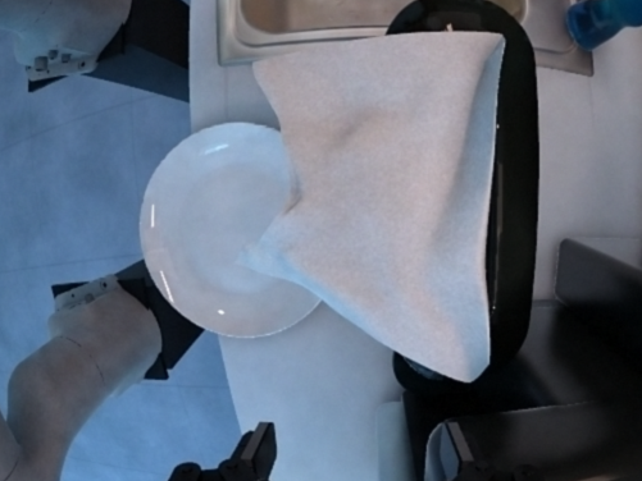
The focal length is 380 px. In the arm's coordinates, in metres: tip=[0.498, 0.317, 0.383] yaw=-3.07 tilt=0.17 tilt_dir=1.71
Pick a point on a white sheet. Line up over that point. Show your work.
White sheet: pixel (368, 172)
Where the gripper would land: (360, 273)
Gap right in the picture ≈ 0.006 m
Gap up in the picture ≈ 0.128 m
Picture right, in the arm's axes = (cos(yaw), sin(yaw)) = (cos(-3.07), sin(-3.07)) = (-0.997, -0.072)
Picture up, in the arm's axes = (-sin(yaw), cos(yaw)) = (0.072, -0.997)
Move = gap right × picture right + gap up × picture up = 0.006 × (-0.997, -0.072) + 0.128 × (0.072, -0.997) = (0.003, -0.128) m
Goal = tip + move = (0.498, 0.317) + (0.003, -0.128) = (0.501, 0.189) m
Distance to move = √(0.003² + (-0.128)²) = 0.128 m
Lined up to begin with (within 0.02 m)? 0.128 ≥ 0.02, so no
